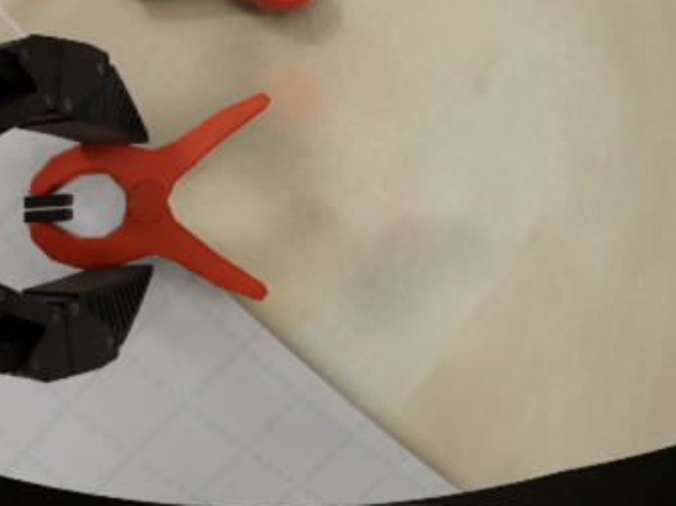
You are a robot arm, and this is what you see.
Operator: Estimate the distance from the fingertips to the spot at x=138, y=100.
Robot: About 0.073 meters.
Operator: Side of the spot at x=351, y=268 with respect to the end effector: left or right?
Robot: Right.
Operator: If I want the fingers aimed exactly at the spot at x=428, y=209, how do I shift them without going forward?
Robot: 0.160 meters to the right, 0.005 meters down.
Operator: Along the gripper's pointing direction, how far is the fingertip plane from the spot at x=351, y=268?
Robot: About 0.083 meters.
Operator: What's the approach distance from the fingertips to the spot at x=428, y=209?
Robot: About 0.102 meters.
